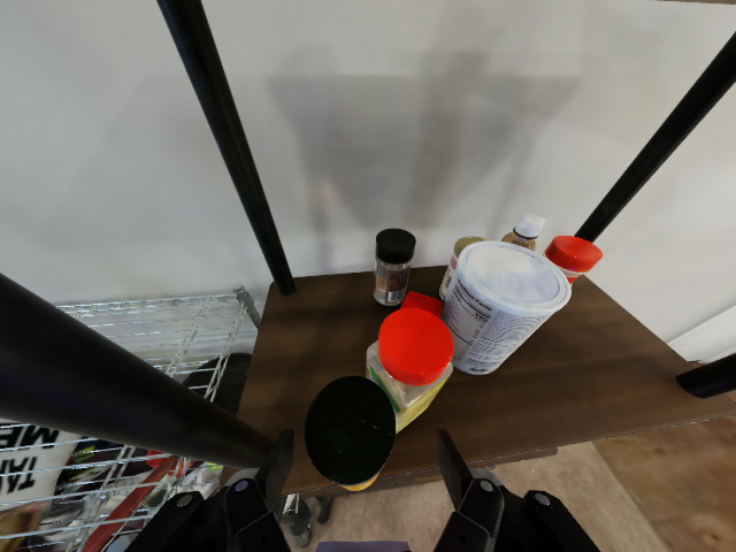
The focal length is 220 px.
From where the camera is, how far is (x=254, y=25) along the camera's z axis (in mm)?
269

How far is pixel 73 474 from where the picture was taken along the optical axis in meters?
0.700

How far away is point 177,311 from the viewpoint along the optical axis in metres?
0.585

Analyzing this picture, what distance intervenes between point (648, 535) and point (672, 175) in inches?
56.19

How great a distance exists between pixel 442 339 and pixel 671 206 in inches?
32.23

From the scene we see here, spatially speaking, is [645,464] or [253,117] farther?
[645,464]

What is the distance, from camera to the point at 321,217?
1.483ft

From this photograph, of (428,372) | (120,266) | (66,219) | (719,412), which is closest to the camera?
(428,372)

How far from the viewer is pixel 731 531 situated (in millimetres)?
908

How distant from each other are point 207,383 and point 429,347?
0.765 metres

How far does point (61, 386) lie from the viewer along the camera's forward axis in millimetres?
69

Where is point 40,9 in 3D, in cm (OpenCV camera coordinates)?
(-36.6, -29.8, 24.4)

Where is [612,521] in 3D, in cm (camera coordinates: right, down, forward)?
(102.8, 103.3, 91.7)

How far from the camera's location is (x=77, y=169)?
0.348 meters

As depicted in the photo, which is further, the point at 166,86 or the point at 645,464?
the point at 645,464

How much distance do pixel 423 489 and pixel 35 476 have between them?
1.217 meters

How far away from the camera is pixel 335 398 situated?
13.9cm
